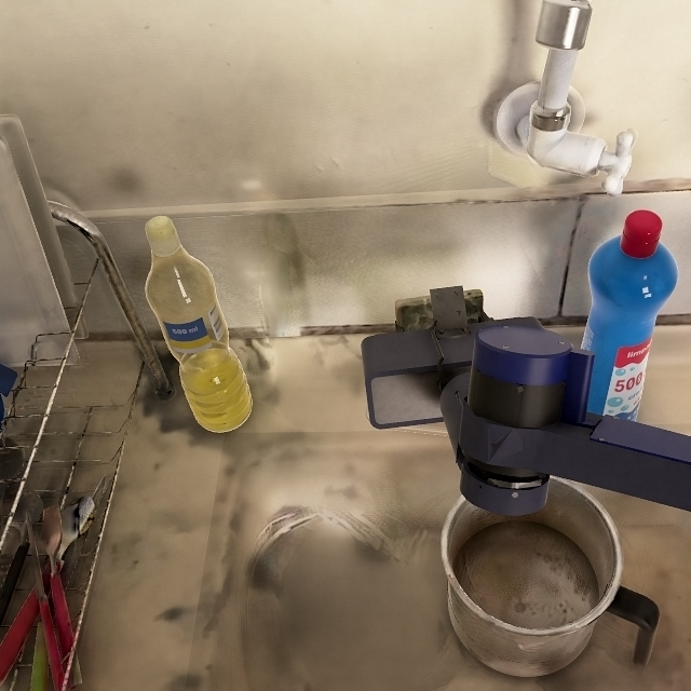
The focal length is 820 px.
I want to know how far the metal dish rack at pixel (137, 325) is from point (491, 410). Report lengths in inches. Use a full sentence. The real-world distance between the metal dish rack at pixel (137, 325) and point (491, 410) is approximately 17.2 inches.
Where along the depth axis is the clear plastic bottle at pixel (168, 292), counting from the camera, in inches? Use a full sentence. The clear plastic bottle at pixel (168, 292) appears at a camera distance of 26.8 inches.
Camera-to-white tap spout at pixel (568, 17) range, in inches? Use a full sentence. From the viewpoint of this photo, the white tap spout at pixel (568, 17) is 15.0 inches away.
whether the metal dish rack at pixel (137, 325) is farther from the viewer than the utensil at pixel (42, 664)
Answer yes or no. Yes
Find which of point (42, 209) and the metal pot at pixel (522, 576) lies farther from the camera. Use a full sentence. When point (42, 209) and the metal pot at pixel (522, 576) are compared by camera distance, the farther is the metal pot at pixel (522, 576).
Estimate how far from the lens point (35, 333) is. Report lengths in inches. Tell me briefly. The range from the camera to point (35, 333) is 27.6 inches.
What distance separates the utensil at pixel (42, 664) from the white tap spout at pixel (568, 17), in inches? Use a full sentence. The utensil at pixel (42, 664) and the white tap spout at pixel (568, 17) sit about 24.1 inches from each other.
